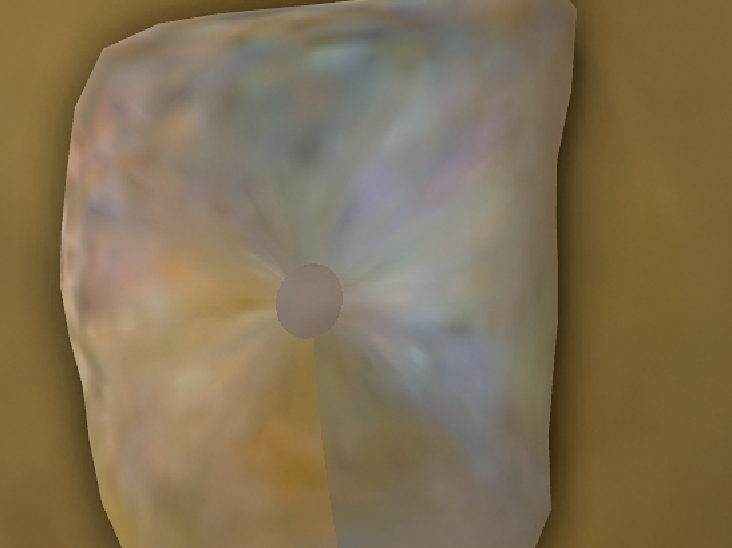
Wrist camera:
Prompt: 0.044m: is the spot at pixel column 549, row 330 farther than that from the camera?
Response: Yes

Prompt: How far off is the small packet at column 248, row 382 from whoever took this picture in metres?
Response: 0.102

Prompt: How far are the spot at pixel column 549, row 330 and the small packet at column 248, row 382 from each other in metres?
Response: 0.028

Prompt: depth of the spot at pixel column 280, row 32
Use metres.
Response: 0.097

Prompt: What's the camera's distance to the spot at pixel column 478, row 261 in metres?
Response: 0.102

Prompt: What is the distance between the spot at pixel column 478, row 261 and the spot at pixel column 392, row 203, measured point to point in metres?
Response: 0.009

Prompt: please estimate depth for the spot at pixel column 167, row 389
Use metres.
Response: 0.102

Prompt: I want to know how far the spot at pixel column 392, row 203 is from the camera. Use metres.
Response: 0.099

